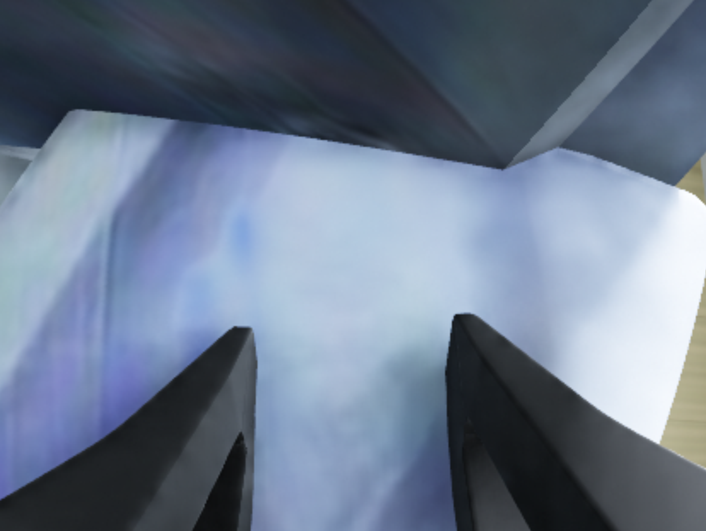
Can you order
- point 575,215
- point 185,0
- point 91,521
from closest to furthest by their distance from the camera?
point 91,521 → point 185,0 → point 575,215

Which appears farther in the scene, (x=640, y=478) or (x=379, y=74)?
(x=379, y=74)

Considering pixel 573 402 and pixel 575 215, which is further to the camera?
pixel 575 215

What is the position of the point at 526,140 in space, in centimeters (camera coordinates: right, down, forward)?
(2.7, -1.9, 8.8)

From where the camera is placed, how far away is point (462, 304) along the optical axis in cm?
8.8

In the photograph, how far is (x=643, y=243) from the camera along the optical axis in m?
0.092

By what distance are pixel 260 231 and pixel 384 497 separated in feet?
0.146

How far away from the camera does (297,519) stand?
0.252 ft

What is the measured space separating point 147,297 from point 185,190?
0.019m

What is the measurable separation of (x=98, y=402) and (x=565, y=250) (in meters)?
0.077

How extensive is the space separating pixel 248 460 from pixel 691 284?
76mm

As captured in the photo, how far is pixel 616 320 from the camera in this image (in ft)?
0.287

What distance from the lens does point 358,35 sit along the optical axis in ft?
0.239

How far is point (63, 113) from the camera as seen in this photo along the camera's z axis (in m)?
0.101

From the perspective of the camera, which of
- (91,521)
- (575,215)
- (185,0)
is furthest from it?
(575,215)

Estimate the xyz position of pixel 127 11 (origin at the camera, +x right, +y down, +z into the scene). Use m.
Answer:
(-0.033, -0.036, 0.074)

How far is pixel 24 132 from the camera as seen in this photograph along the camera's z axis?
0.109 m

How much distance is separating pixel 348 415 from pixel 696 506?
5.5 cm

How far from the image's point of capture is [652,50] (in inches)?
2.86

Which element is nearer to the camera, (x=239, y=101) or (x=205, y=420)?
(x=205, y=420)

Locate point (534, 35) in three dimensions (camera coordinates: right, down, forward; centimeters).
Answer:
(2.3, -2.8, 6.7)

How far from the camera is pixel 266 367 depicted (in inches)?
3.31
